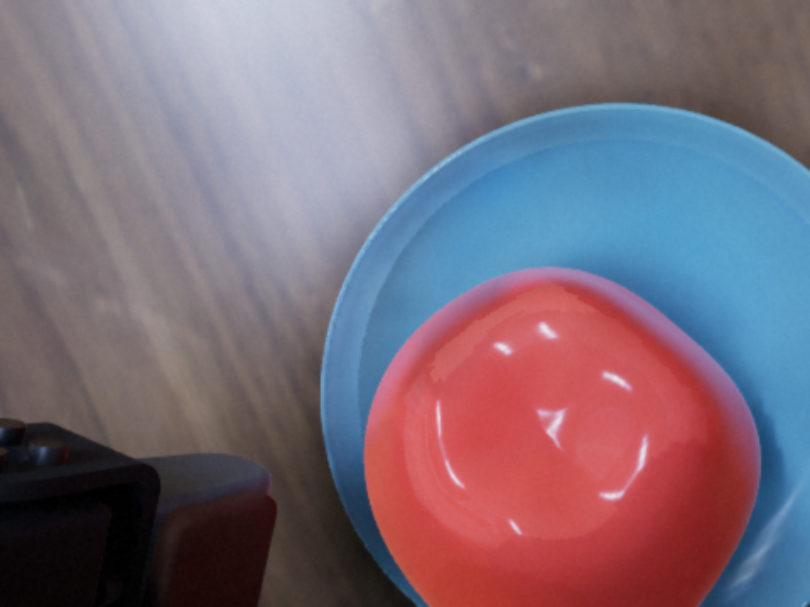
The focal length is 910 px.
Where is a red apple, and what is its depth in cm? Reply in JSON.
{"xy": [498, 440], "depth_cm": 10.7}
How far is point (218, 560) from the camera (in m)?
0.11
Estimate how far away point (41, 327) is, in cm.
16.2
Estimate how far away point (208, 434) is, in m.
0.17
